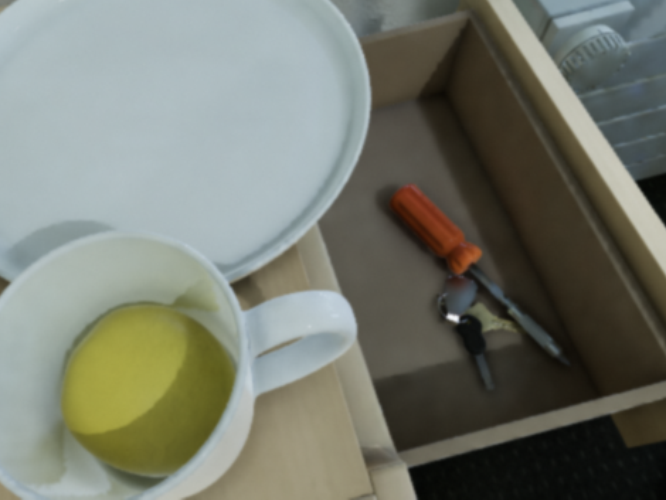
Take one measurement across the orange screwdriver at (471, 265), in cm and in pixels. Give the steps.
Actual span: about 18.8 cm
Opposite edges: (396, 191), (569, 363)
Apparent span = sqrt((569 - 396)^2 + (363 - 191)^2) = 244 px
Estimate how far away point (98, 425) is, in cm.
20.1
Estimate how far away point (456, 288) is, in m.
0.454
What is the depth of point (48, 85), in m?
0.352
